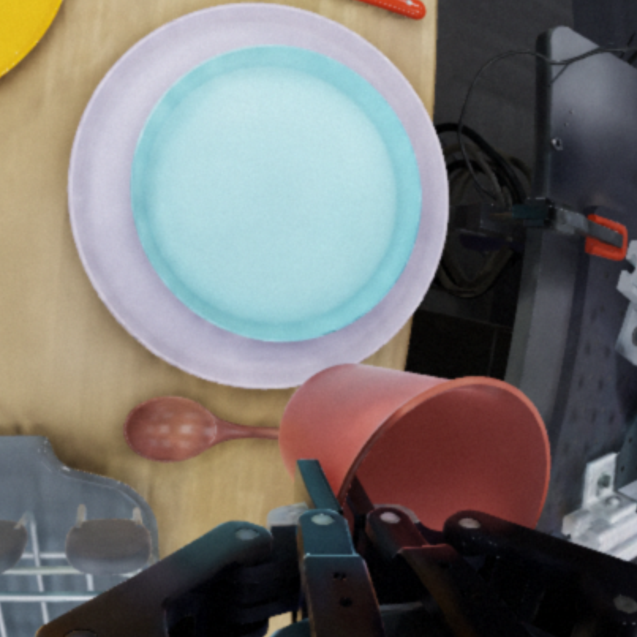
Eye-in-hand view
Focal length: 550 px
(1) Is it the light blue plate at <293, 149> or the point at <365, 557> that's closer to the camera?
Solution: the point at <365, 557>
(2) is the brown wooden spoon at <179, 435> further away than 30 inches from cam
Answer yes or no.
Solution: no
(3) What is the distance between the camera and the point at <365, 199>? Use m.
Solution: 0.362 metres
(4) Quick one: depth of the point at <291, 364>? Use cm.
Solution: 35.7 centimetres
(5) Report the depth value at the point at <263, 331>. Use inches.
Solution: 13.2 inches
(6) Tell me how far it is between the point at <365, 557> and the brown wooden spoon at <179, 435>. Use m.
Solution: 0.238 metres
